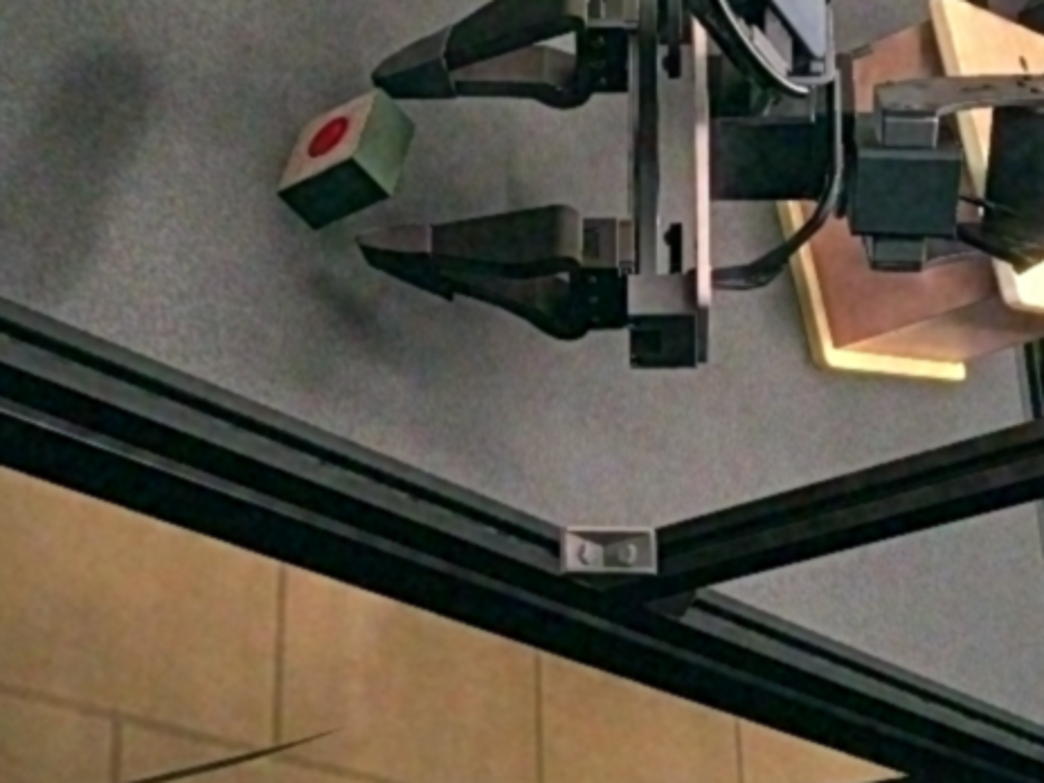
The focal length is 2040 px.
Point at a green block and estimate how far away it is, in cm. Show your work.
Position in the image: (338, 142)
Opposite edges: (277, 195), (415, 126)
Span in pixels = √((415 - 277)² + (195 - 126)²) = 154 px
Physical span ≈ 5.4 cm
Distance = focal length · physical span / span in pixels = 2040 · 5.4 / 154 = 71.5 cm
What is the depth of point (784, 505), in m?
0.709
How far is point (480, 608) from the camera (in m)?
0.746
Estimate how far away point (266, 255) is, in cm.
68.6
